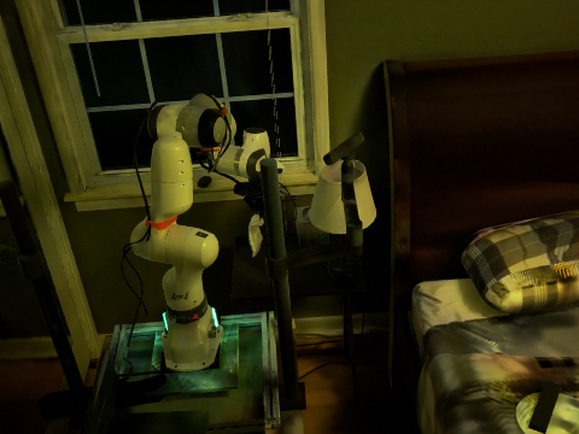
Input: Roughly how far is pixel x=405, y=153 from the white tissue @ x=255, y=220 in the actual scene? (Unit: m) Just the number.
Output: 0.58
Input: Can you measure pixel x=216, y=341 to the remote control @ x=545, y=403? (Unit: m) Just the number.
Output: 0.94
Input: Estimate the true distance between pixel x=27, y=200 and pixel x=327, y=121. (Unit: m) Just the number.
Output: 1.12
